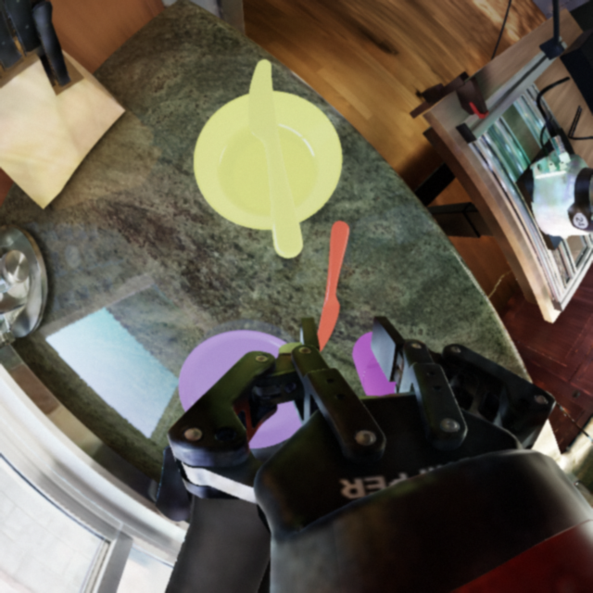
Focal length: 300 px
- estimated depth of the black knife handle at [60, 69]: 16.1 cm
- far object the yellow knife at [261, 119] vs the spot at [350, 578]: the yellow knife at [261, 119]
- farther from viewpoint the red-orange knife at [339, 247] vs the spot at [460, 510]: the red-orange knife at [339, 247]
- the spot at [498, 443] depth: 6.8 cm
- the spot at [250, 545] depth (from camera): 29.4 cm
